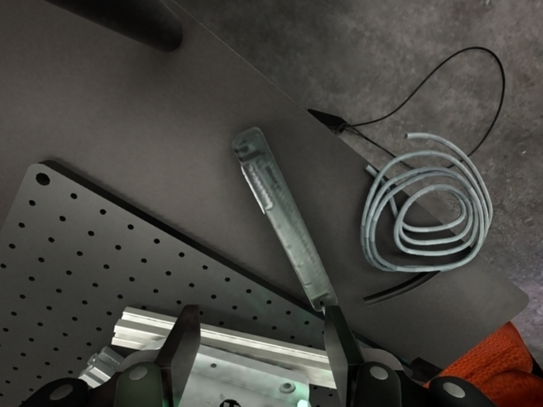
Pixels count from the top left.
Input: Estimate the distance that separates the coiled cord seen at (481, 210) and the spot at pixel (90, 252).
[A] 8.2 cm [B] 17.2 cm [C] 36.5 cm
Output: C
Input: Camera distance of the grey-green bar seen at (252, 150)?
[A] 11.5 cm [B] 32.5 cm [C] 54.7 cm [D] 19.4 cm
Output: D
Input: Depth of the coiled cord seen at (481, 210) from the viewer?
[A] 46.9 cm [B] 25.6 cm [C] 14.0 cm
Output: B
Input: How far is it from the grey-green bar seen at (252, 150) over to the spot at pixel (242, 180)?
[A] 37.8 cm [B] 5.3 cm [C] 10.2 cm [D] 19.6 cm
Output: B
